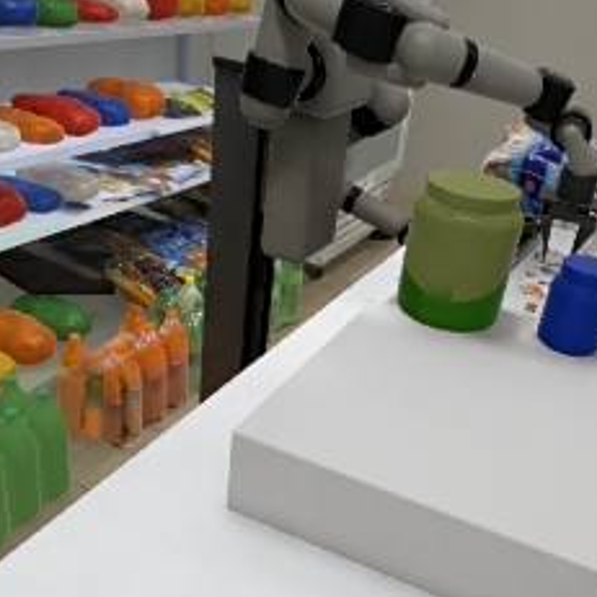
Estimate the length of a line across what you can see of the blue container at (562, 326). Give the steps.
Real span ≈ 10.8 cm
Edges: (563, 353), (596, 256)
Span in pixels = √((596 - 563)² + (353 - 256)²) = 102 px
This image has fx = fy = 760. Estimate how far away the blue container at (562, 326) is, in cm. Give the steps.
Depth = focal length · real span / span in pixels = 760 · 10.8 / 102 = 80.5 cm
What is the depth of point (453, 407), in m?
0.696
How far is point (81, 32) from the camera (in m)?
2.147
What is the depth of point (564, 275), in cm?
79.1
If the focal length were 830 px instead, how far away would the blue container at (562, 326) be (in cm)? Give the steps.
Depth = focal length · real span / span in pixels = 830 · 10.8 / 102 = 87.9 cm
